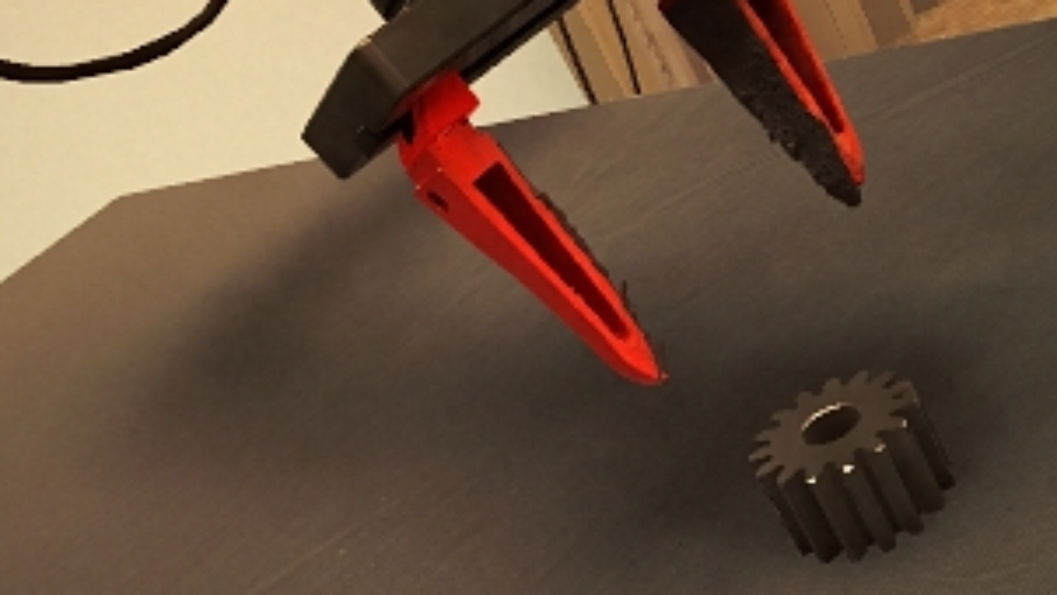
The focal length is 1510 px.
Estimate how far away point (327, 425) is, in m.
0.586
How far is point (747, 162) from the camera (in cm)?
59.9
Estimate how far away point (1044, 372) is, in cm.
37.9
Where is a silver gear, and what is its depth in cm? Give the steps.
Location: (862, 456)
Edge pixels: (775, 507), (934, 427)
Size in the image = √((934 − 775)² + (507 − 427)²) = 178 px
Real size ≈ 4.1 cm
Depth = focal length × real size / size in the image = 1510 × 4.1 / 178 = 34.8 cm
